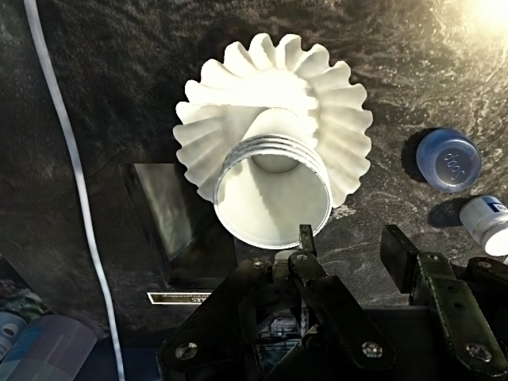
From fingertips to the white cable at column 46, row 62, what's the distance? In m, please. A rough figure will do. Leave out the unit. 0.30
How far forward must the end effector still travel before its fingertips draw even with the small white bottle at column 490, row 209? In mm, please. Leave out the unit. 172
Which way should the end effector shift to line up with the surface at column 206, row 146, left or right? left
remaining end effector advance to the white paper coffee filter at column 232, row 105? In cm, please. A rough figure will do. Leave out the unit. 17
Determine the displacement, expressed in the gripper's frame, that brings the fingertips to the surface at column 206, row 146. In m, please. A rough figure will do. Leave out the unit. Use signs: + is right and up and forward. (-0.12, 0.03, 0.15)
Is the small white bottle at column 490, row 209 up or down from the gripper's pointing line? down
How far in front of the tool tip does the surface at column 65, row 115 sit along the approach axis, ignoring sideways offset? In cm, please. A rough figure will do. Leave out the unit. 15
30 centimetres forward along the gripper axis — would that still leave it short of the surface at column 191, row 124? no
